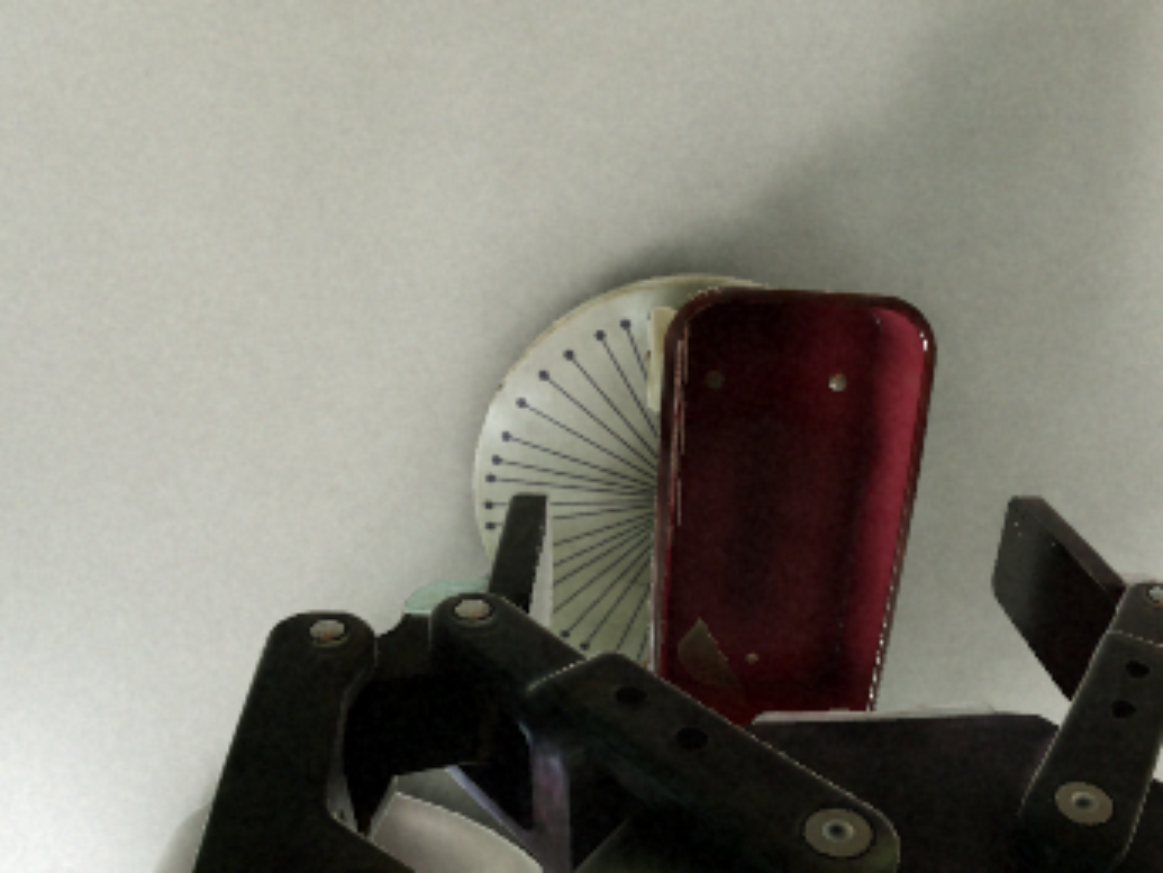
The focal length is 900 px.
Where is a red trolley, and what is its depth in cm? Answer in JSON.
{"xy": [743, 473], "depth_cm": 17.9}
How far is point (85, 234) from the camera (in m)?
0.185
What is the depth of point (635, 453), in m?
0.203
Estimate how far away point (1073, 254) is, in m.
0.200
